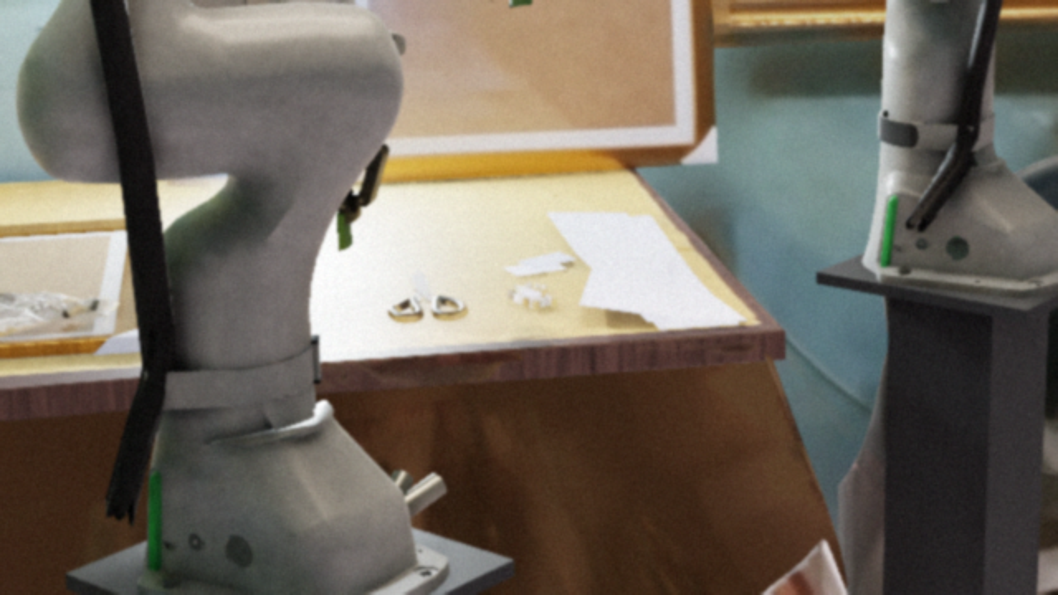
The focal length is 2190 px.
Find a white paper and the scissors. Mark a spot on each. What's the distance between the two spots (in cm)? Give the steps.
White paper: pixel (643, 288), depth ≈ 213.4 cm
Scissors: pixel (394, 313), depth ≈ 208.8 cm
Offset in the image plane ≈ 24.2 cm
Depth offset = 213.4 − 208.8 = 4.6 cm
Straight-line distance = √(offset in the image plane² + depth offset²) = √(24.2² + 4.6²) = 24.6 cm
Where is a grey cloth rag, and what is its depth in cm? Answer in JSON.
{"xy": [15, 319], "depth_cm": 205.4}
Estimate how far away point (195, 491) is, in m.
1.47
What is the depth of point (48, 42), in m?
1.39
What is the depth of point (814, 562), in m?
2.07
